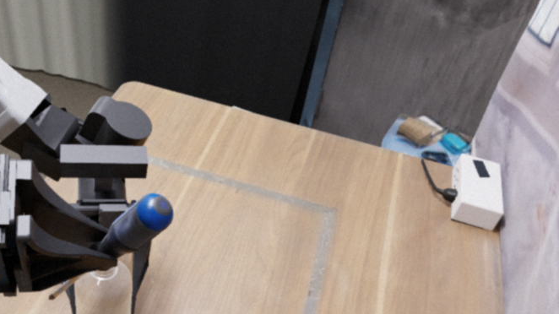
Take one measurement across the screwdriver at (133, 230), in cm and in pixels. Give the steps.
True span ≈ 3.3 cm
Endpoints: (120, 215), (145, 244)
Span in pixels = √((145 - 120)² + (244 - 215)²) = 38 px
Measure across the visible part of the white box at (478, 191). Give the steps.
True span ≈ 7.6 cm
Endpoints: (456, 191), (502, 192)
Span in pixels = √((502 - 456)² + (192 - 191)²) = 46 px
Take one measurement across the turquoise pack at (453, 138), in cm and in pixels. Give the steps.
True span ≈ 9.4 cm
Endpoints: (445, 131), (464, 147)
Span in pixels = √((464 - 445)² + (147 - 131)²) = 25 px
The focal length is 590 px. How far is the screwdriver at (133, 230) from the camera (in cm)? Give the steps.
Depth = focal length × true span / span in pixels = 590 × 3.3 / 38 = 51.2 cm
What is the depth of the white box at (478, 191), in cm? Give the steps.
Depth = focal length × true span / span in pixels = 590 × 7.6 / 46 = 97.5 cm
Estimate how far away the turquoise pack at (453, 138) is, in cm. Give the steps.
Depth = focal length × true span / span in pixels = 590 × 9.4 / 25 = 221.8 cm
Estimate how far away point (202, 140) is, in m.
1.078
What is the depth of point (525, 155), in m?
0.948
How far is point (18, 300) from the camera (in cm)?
78.9
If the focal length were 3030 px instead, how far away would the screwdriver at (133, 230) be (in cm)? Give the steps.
Depth = focal length × true span / span in pixels = 3030 × 3.3 / 38 = 263.1 cm
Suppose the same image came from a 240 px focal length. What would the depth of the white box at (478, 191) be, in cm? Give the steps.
Depth = focal length × true span / span in pixels = 240 × 7.6 / 46 = 39.7 cm
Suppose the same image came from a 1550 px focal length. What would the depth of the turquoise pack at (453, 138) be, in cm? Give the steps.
Depth = focal length × true span / span in pixels = 1550 × 9.4 / 25 = 582.8 cm
